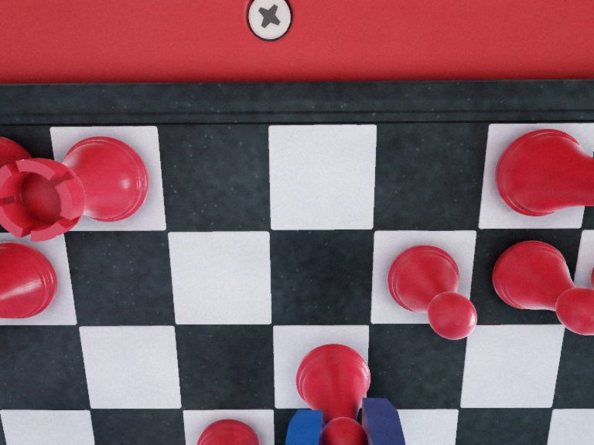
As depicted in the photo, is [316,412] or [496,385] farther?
[496,385]

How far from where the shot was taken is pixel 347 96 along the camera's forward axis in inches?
3.15

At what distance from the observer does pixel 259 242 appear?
8.6cm

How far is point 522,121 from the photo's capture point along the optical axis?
80 millimetres

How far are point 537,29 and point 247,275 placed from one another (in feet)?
0.257

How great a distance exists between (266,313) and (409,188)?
0.041 metres

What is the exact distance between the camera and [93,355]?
0.093 m

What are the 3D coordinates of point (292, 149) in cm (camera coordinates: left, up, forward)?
(0.1, 1.5, 8.2)

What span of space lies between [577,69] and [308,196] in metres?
0.062

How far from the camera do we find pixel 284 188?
83 mm

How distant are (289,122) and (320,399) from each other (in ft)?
0.172

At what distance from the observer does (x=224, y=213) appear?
3.35 inches

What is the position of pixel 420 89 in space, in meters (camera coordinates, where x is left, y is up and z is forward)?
(-0.024, 0.026, 0.080)

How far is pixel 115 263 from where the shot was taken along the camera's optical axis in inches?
3.45

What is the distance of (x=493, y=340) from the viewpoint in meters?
0.091

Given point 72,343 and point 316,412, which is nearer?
point 316,412

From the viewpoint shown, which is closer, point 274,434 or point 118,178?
point 118,178
